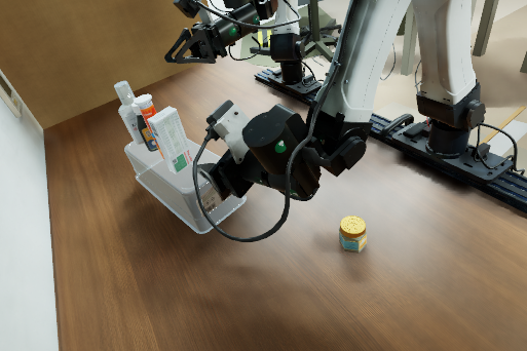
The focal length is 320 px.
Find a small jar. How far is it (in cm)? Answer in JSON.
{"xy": [360, 244], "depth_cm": 52.3}
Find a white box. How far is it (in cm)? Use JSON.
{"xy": [163, 132], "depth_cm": 58.7}
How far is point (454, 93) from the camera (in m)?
0.491
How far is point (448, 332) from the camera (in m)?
0.421
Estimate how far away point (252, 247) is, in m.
0.594
